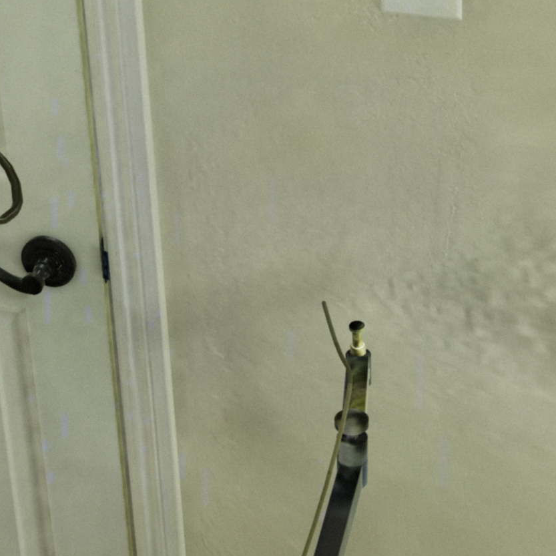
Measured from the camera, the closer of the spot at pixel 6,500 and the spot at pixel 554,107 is the spot at pixel 554,107.
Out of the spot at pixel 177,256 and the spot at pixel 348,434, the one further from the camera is the spot at pixel 177,256.
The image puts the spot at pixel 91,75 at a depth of 2.4 m.
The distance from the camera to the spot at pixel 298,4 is 2.3 m.
